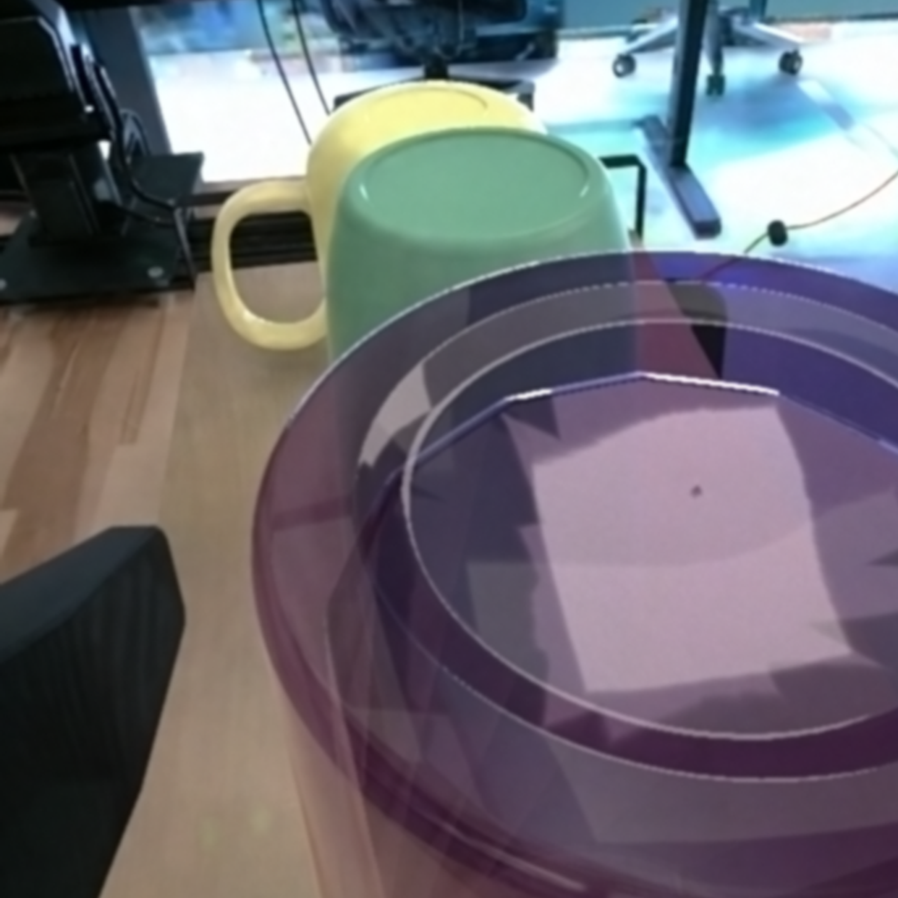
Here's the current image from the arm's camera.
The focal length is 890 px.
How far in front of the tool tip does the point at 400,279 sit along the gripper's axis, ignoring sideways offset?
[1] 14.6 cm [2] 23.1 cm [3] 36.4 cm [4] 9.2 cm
4

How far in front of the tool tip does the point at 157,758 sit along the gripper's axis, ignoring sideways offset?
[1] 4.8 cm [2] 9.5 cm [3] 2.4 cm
2

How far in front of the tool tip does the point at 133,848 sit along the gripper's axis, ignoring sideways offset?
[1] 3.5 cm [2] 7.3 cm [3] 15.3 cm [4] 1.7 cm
2

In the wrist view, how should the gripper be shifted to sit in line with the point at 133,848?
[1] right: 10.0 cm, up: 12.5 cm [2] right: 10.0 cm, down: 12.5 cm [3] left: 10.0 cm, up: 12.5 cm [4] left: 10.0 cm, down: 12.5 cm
4

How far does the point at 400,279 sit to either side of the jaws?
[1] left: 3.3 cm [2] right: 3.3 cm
1

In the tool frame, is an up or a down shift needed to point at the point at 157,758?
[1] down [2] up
1

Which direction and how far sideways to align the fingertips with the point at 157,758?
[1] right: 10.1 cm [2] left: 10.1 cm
2

